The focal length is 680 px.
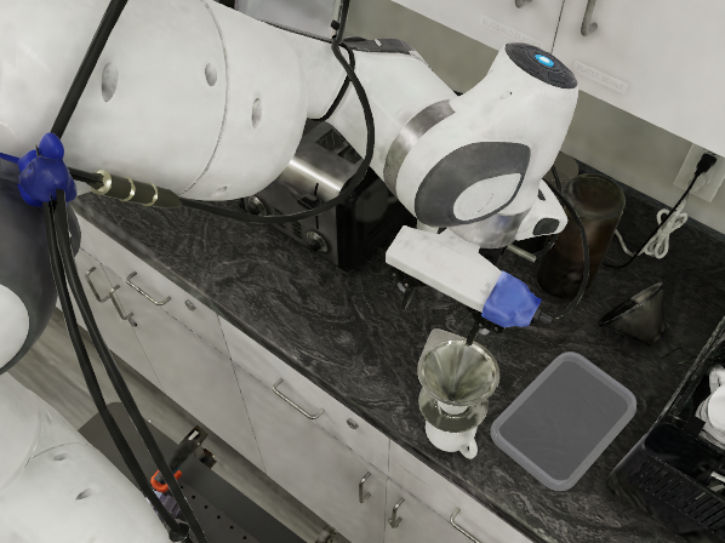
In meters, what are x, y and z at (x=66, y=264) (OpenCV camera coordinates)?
(-0.121, 0.000, 0.290)

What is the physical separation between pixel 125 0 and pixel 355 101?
32.0 cm

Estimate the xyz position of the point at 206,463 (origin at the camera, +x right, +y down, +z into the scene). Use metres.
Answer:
(-0.250, 0.318, 1.080)

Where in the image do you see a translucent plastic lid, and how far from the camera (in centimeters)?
(582, 396), 105.1 centimeters

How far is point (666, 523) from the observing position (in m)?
0.892

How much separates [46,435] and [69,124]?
0.337m

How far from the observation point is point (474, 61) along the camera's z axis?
1.322 m

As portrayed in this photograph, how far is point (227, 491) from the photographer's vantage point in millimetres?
994

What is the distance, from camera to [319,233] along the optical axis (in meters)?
1.198

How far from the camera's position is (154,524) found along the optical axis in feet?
1.782

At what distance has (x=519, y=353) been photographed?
43.75 inches

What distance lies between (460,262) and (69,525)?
40.6 cm

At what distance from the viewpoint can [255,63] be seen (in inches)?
15.30

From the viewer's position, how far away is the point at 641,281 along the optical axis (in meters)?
1.212
